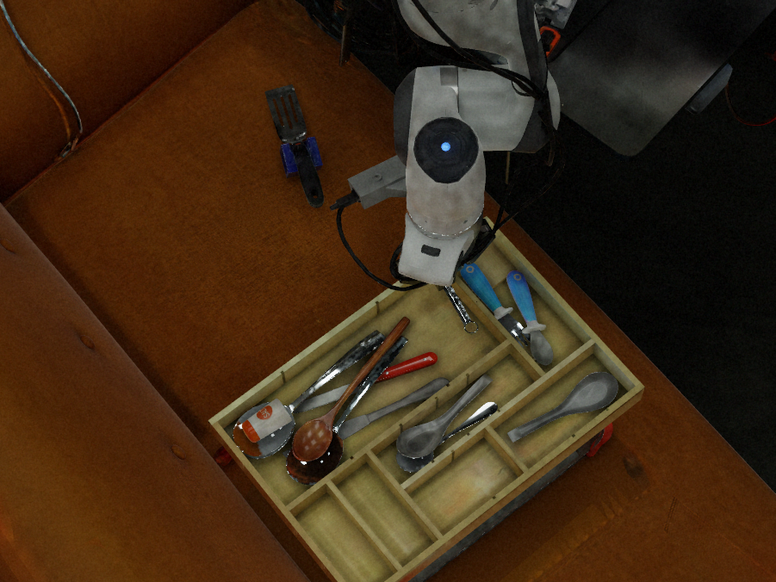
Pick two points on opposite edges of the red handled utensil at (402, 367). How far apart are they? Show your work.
Real size ≈ 7.6 cm
Endpoints: (379, 375), (437, 356)
Size in pixels = √((437 - 379)² + (375 - 356)²) = 61 px
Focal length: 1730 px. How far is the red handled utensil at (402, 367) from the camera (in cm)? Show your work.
Distance = focal length × real size / size in pixels = 1730 × 7.6 / 61 = 215.5 cm
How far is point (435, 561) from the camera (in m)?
2.177
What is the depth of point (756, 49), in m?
3.031
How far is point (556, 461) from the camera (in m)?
2.106
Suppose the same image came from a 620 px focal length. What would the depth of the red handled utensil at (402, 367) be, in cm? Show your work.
Distance = focal length × real size / size in pixels = 620 × 7.6 / 61 = 77.2 cm
